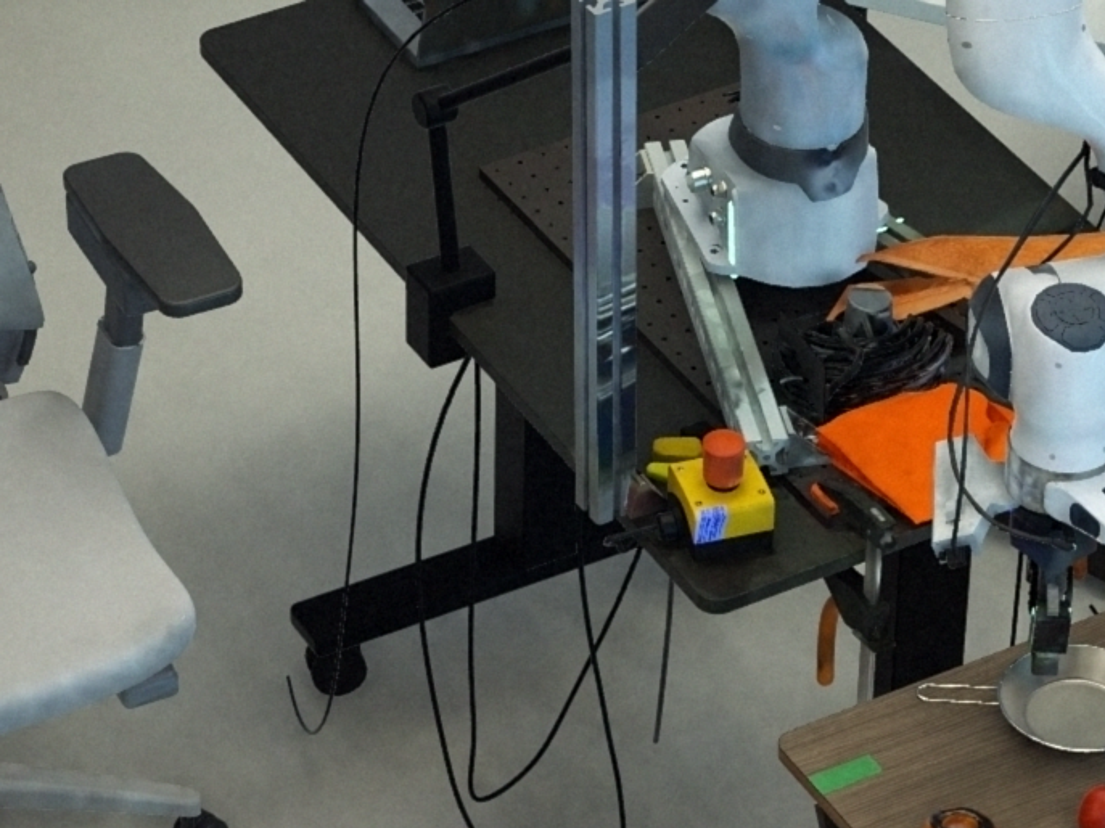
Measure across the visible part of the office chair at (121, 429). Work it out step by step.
Physical size: about 52.9 cm
Endpoints: (121, 153), (121, 703)
Apparent size = 703 - 153 = 550 px
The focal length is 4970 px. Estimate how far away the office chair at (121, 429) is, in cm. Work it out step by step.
Depth = focal length * physical size / apparent size = 4970 * 52.9 / 550 = 478.0 cm
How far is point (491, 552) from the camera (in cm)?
526.9
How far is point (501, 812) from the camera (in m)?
5.12
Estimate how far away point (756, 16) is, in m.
4.26
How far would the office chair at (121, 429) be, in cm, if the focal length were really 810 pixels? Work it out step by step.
Depth = focal length * physical size / apparent size = 810 * 52.9 / 550 = 77.9 cm
